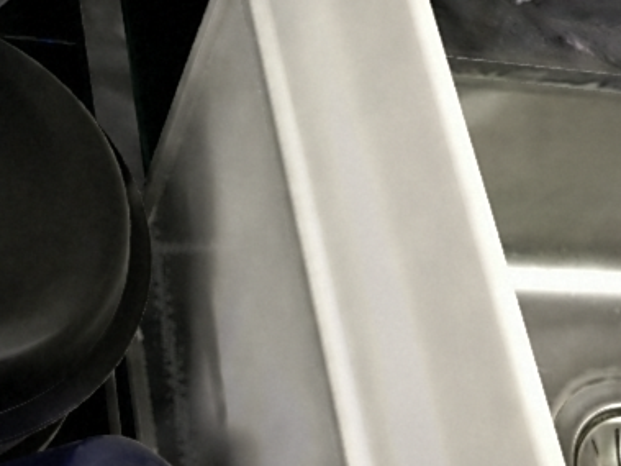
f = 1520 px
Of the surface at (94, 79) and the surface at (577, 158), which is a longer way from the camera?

surface at (577, 158)

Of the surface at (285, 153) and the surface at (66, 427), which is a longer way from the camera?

surface at (66, 427)

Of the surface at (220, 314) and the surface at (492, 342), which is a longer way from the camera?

surface at (220, 314)

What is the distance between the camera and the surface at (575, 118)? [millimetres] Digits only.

697

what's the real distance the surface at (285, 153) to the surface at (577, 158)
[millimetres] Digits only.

477

